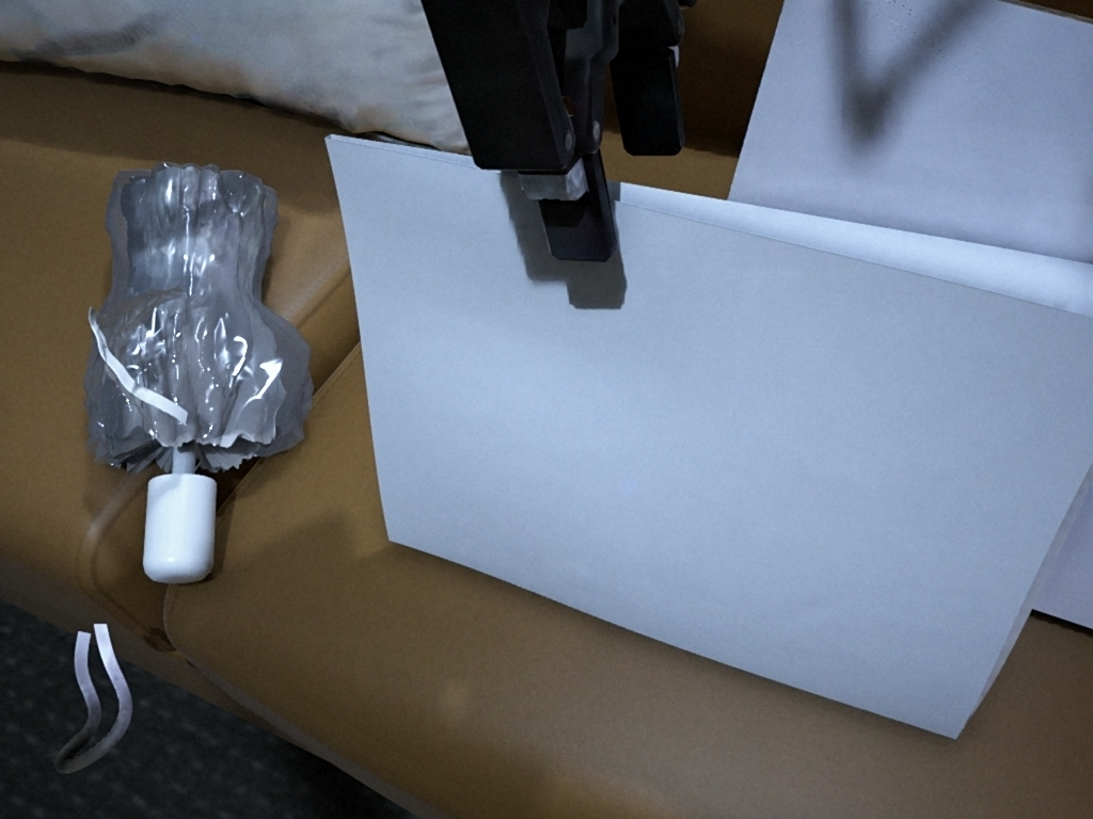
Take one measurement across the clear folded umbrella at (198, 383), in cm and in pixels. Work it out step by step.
Real size ≈ 24.8 cm
Edges: (198, 166), (198, 579)
Apparent size = 579 - 166 = 413 px
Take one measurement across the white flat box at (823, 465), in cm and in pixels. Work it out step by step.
Real size ≈ 29.2 cm
Edges: (366, 387), (1078, 510)
Apparent size = sqrt((1078 - 366)^2 + (510 - 387)^2) = 723 px
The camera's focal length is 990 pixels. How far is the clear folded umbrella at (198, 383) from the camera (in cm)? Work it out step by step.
Depth = focal length * real size / apparent size = 990 * 24.8 / 413 = 59.4 cm
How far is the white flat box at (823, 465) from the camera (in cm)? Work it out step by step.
Depth = focal length * real size / apparent size = 990 * 29.2 / 723 = 40.0 cm
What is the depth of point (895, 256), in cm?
32.1
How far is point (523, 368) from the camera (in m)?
0.411
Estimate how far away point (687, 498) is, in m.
0.404
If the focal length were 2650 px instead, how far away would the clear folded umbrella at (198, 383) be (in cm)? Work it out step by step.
Depth = focal length * real size / apparent size = 2650 * 24.8 / 413 = 159.1 cm
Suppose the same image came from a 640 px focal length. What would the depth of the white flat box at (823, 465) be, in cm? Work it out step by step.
Depth = focal length * real size / apparent size = 640 * 29.2 / 723 = 25.8 cm
